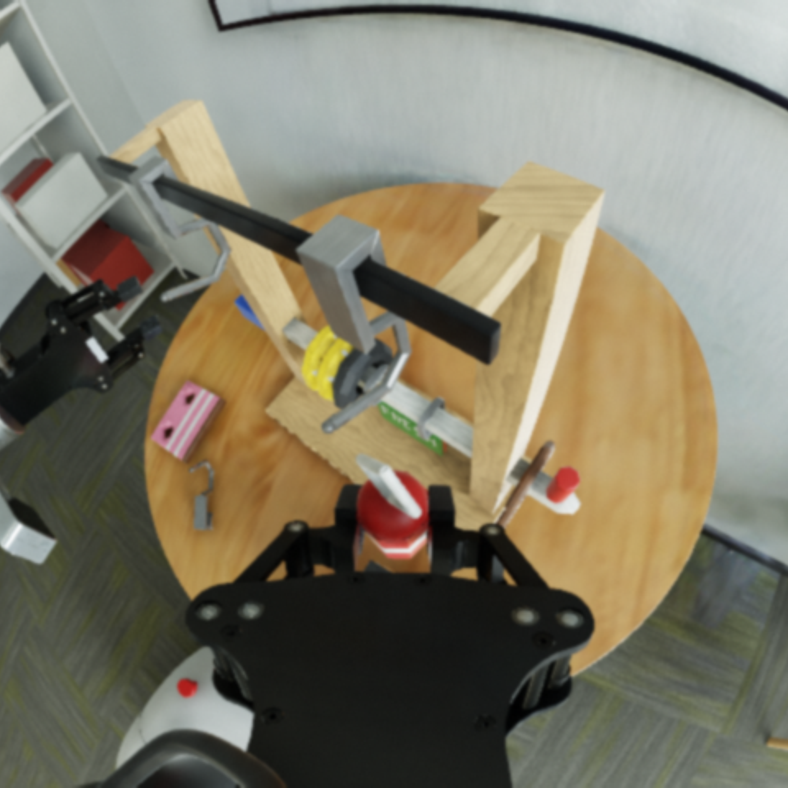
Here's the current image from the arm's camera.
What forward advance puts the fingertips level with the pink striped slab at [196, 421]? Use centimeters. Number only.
23.6
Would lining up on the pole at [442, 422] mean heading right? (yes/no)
yes
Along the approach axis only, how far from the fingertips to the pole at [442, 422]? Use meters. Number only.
0.118
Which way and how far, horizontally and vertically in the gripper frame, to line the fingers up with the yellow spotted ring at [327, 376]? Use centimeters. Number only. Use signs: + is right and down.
(-5.0, -1.4)
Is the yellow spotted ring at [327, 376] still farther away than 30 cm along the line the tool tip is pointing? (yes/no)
no
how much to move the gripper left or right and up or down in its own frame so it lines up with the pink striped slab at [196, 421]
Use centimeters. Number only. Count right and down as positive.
(-20.9, 5.3)
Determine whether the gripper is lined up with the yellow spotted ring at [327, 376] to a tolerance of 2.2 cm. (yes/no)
no
